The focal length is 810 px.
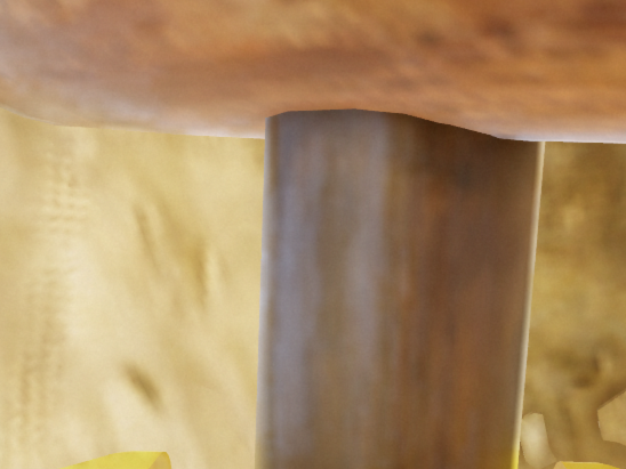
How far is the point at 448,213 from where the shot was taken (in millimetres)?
61

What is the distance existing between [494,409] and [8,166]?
7.5 cm

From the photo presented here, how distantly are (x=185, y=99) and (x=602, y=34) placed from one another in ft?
0.138

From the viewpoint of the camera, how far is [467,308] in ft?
0.207

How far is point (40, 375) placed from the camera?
0.105 metres

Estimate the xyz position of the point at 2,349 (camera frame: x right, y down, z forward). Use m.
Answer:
(-0.038, 0.014, 0.101)

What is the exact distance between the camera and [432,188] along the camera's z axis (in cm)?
6.1

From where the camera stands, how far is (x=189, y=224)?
13.1 cm

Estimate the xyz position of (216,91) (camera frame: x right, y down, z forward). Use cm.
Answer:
(-0.8, -1.2, 7.0)

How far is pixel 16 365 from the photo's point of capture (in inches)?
4.02

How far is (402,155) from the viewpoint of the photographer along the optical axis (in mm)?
61

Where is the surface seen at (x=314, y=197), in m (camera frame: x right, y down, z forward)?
(0.000, -0.003, 0.067)

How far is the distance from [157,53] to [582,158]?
0.086 metres

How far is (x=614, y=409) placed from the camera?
13.9 cm

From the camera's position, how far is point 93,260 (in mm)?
117
